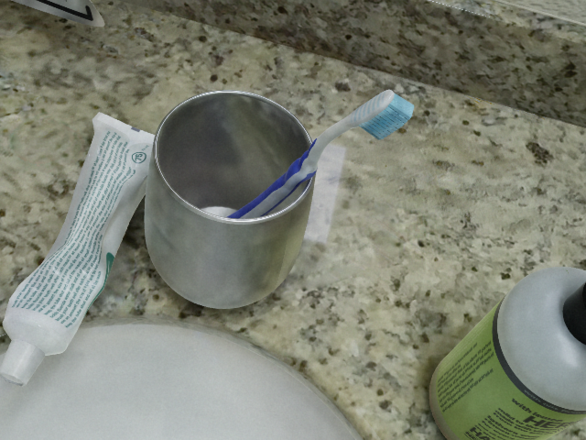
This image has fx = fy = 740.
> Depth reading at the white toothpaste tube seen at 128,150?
44.7 cm
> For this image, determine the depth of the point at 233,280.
37.7 cm
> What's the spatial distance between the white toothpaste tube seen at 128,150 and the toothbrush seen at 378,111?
20.3 cm
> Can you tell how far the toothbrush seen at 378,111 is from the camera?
29.5 cm
